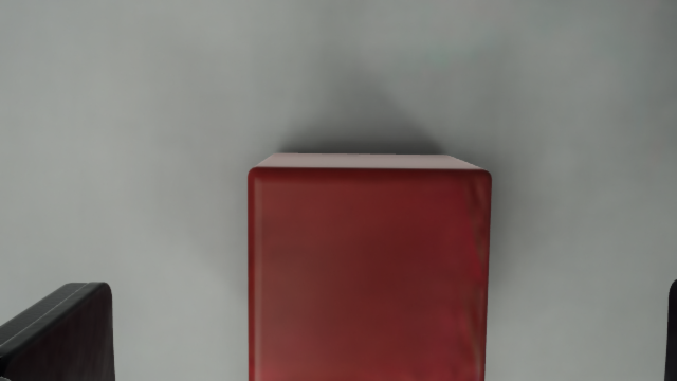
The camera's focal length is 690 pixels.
(1) Camera-to-pixel (436, 361) range?
[A] 14.2 cm
[B] 30.2 cm
Solution: A
(2) I need the actual distance from pixel (332, 368) to pixel (501, 103), not the on-screen one.
[A] 8.8 cm
[B] 4.2 cm
Solution: A
(3) From the camera's point of view, which is nearer: pixel (146, 361) or pixel (332, 368)?
[A] pixel (332, 368)
[B] pixel (146, 361)
Solution: A
